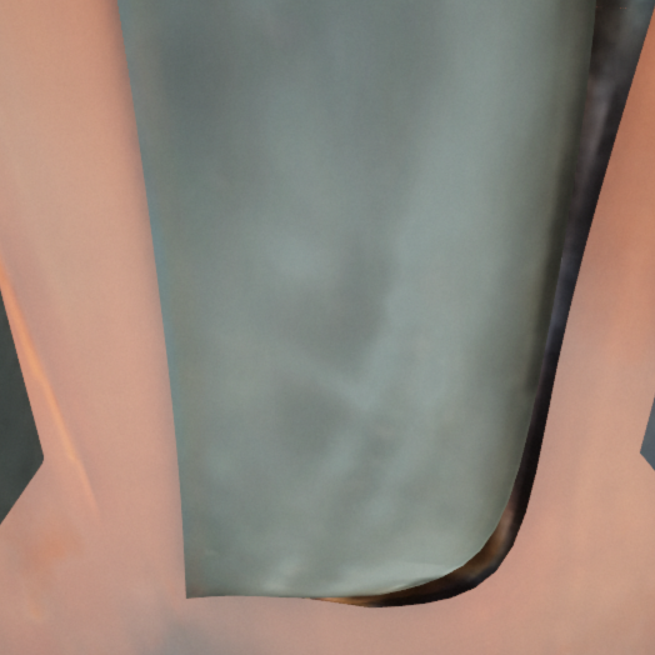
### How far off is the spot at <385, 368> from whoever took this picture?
3.0 inches from the camera.

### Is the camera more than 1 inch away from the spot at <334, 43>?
yes

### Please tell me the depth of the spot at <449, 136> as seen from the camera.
The camera is 2.5 inches from the spot at <449, 136>.

